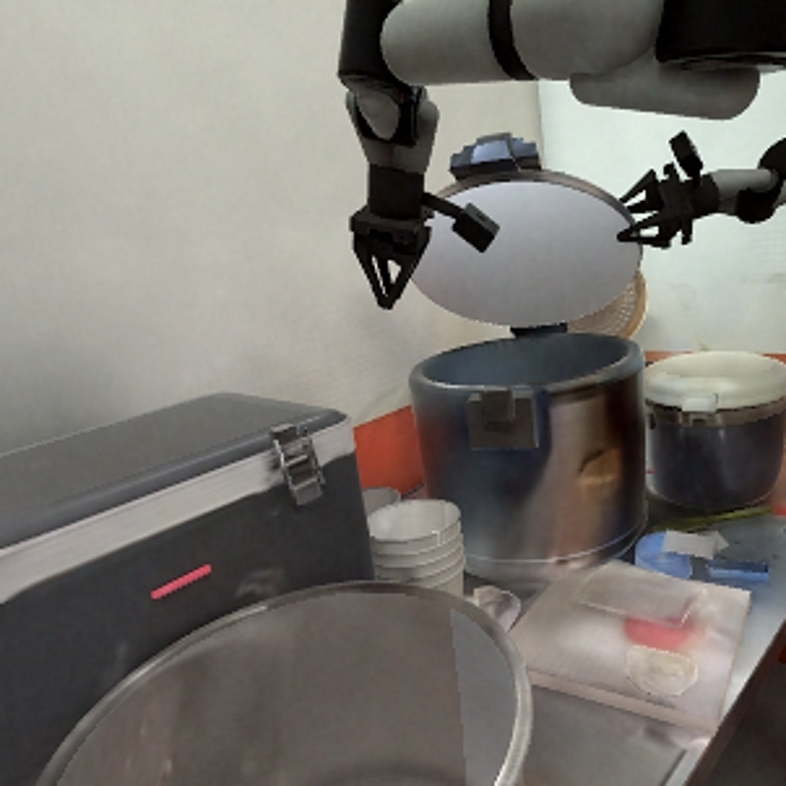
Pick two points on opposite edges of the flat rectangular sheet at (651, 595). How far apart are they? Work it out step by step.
Actual span ≈ 15.0 cm
Edge pixels: (588, 578), (691, 607)
Span in the image = sqrt((691 - 588)^2 + (607 - 578)^2) = 107 px
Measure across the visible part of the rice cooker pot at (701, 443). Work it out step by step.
Actual span ≈ 28.2 cm
Edge pixels: (719, 352), (719, 509)
Span in the image = 509 - 352 = 157 px
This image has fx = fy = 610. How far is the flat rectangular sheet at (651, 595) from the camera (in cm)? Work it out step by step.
Distance = focal length * actual span / span in the image = 610 * 15.0 / 107 = 85.5 cm
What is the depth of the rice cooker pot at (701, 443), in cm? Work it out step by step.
Distance = focal length * actual span / span in the image = 610 * 28.2 / 157 = 109.6 cm
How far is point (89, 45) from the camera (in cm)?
81.1
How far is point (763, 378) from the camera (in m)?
0.996
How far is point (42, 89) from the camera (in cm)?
78.1
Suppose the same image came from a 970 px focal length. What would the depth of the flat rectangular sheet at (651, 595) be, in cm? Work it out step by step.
Distance = focal length * actual span / span in the image = 970 * 15.0 / 107 = 136.0 cm
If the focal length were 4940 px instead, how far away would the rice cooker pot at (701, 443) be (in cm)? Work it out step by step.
Distance = focal length * actual span / span in the image = 4940 * 28.2 / 157 = 887.3 cm
